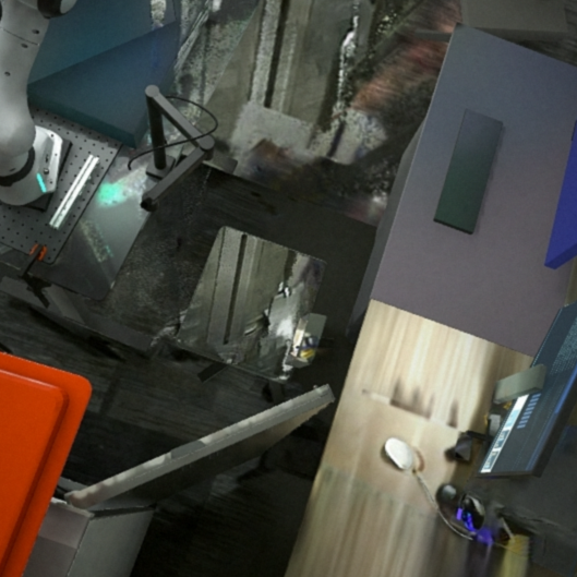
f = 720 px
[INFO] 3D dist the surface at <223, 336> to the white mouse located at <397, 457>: 71 centimeters
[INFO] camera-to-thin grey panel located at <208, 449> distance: 110 centimeters
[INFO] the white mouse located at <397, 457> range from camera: 212 centimeters
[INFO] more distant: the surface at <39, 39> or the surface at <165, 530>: the surface at <165, 530>
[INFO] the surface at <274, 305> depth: 249 centimeters
